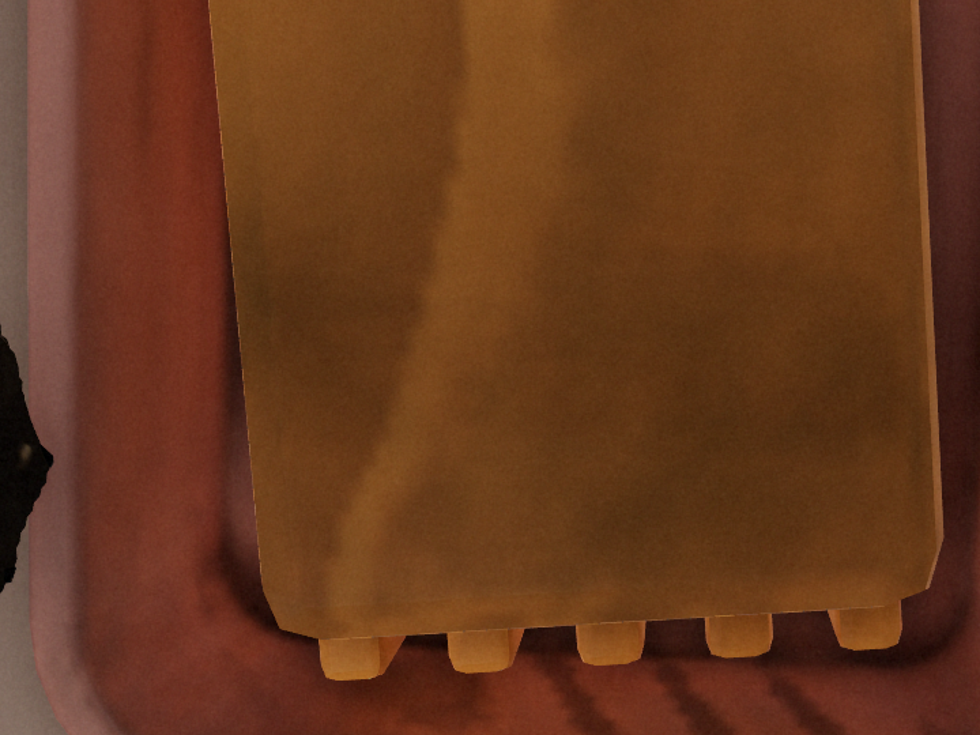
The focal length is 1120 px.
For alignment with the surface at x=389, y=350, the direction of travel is left.
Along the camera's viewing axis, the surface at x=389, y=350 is 102 millimetres out.
